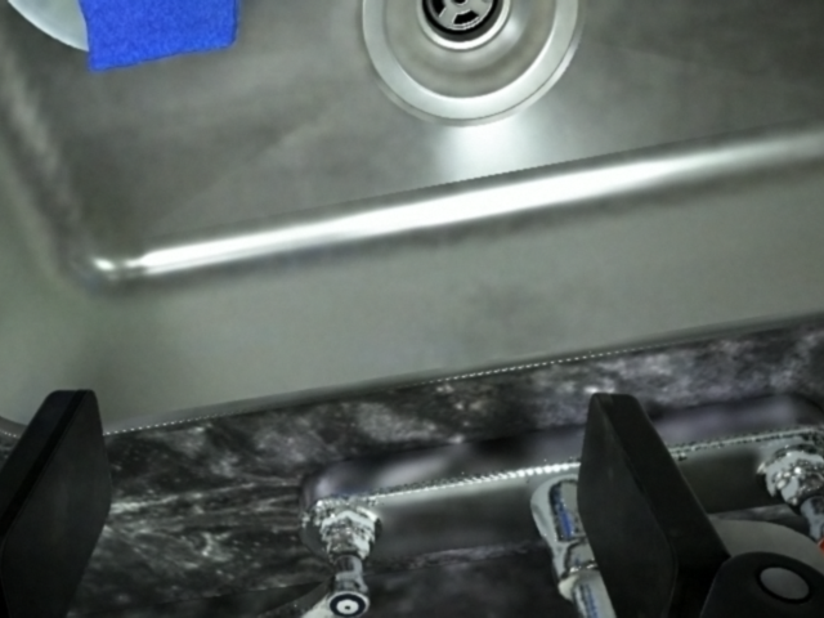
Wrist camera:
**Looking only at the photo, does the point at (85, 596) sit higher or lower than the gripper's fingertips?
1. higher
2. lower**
2

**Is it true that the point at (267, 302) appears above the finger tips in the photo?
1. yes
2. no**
1

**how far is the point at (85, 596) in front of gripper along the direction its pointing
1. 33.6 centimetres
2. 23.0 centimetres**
2

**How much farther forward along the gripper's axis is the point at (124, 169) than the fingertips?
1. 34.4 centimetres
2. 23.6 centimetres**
1

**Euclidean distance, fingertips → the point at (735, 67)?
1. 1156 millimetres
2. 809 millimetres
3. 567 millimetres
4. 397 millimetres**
4

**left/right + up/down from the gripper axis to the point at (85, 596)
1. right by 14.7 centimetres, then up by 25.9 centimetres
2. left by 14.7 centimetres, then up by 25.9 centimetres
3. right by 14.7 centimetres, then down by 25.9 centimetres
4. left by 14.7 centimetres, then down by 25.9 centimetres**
4

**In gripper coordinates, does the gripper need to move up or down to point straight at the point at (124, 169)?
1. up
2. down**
2

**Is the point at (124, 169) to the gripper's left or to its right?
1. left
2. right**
1

